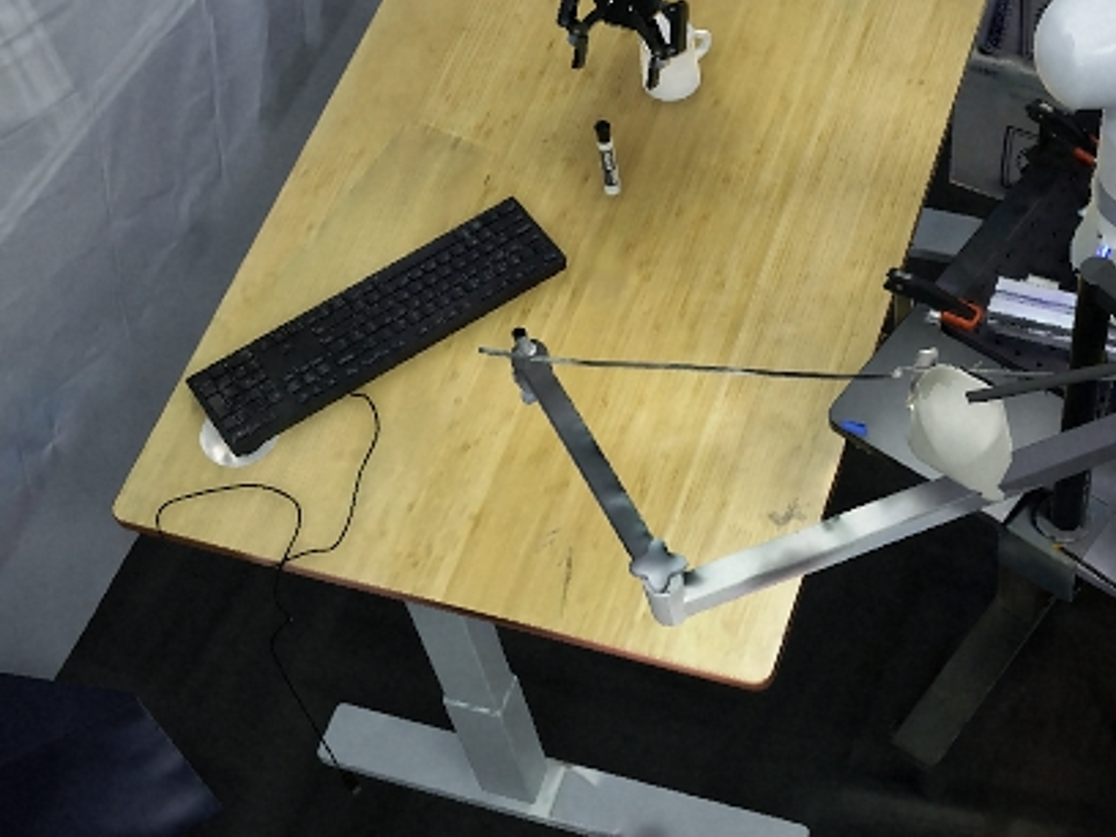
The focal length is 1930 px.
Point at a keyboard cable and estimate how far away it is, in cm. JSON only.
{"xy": [354, 783], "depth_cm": 245.0}
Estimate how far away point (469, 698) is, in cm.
238.6
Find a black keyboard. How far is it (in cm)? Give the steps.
Pixel: (395, 329)
Edge pixels: (211, 418), (541, 229)
Size in pixels = √((541 - 211)² + (418 - 229)²) = 380 px
Real size ≈ 43.7 cm
Distance = focal length × real size / size in pixels = 1930 × 43.7 / 380 = 221.9 cm
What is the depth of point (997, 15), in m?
2.893
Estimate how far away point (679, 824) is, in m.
2.618
